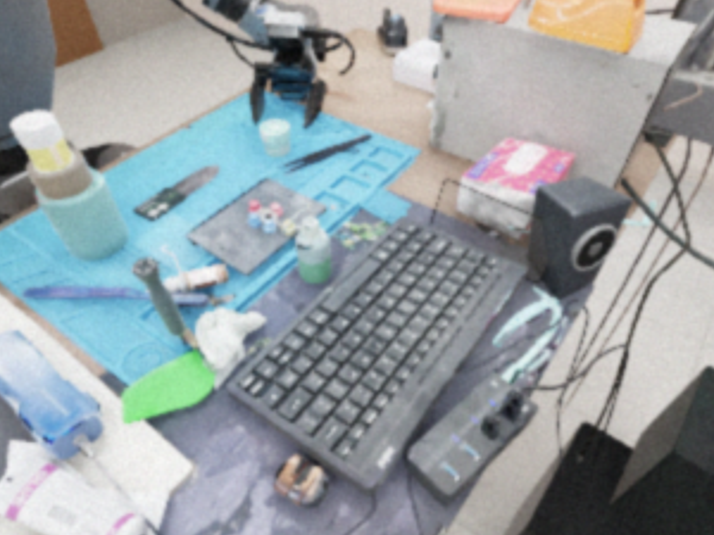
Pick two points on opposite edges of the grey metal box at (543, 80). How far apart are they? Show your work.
Physical size ≈ 23.3 cm
Endpoints: (440, 48), (656, 115)
Size in the image = √((656 − 440)² + (115 − 48)²) = 226 px
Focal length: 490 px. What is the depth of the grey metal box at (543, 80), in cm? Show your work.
Distance = focal length × physical size ÷ size in the image = 490 × 23.3 ÷ 226 = 50.5 cm
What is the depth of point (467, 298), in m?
0.457
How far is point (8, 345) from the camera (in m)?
0.397
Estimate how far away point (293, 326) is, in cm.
44.1
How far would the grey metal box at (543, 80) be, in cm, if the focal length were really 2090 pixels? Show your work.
Distance = focal length × physical size ÷ size in the image = 2090 × 23.3 ÷ 226 = 215.5 cm
